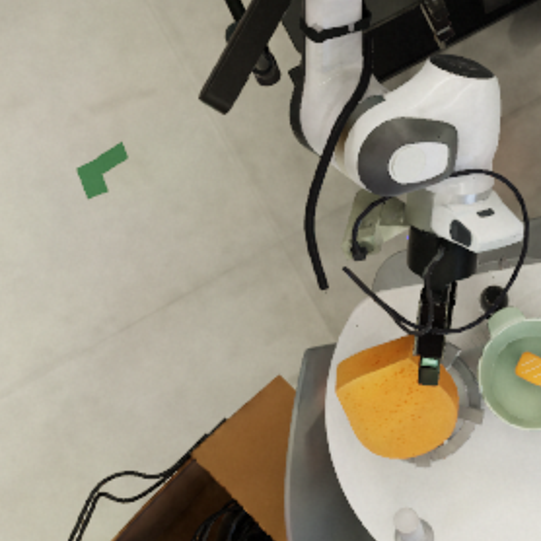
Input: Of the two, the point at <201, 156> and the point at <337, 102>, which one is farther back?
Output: the point at <201, 156>
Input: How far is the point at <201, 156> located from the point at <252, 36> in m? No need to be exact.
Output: 1.1m
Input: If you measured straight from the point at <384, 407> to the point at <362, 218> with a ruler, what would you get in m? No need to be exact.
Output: 0.2m
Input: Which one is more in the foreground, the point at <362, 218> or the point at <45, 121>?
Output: the point at <362, 218>
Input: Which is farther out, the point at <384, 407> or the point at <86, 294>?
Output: the point at <86, 294>
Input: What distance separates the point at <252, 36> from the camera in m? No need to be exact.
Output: 4.4m
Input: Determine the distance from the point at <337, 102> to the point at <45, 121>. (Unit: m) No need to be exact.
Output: 1.3m
